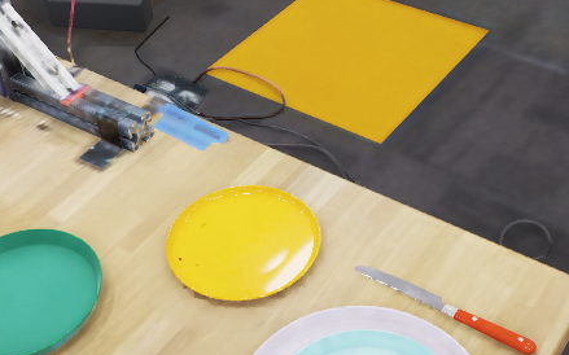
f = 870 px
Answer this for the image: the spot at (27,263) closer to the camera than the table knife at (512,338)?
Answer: no
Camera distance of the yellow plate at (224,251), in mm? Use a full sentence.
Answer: The range from the camera to the yellow plate at (224,251) is 986 mm.
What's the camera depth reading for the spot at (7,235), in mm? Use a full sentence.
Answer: The camera is separated from the spot at (7,235) by 1008 mm.
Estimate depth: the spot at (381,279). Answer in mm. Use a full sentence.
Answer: Along the camera's viewing axis, the spot at (381,279) is 945 mm out.
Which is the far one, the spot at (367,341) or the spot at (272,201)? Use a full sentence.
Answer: Between the spot at (367,341) and the spot at (272,201), the more distant from the lens is the spot at (272,201).
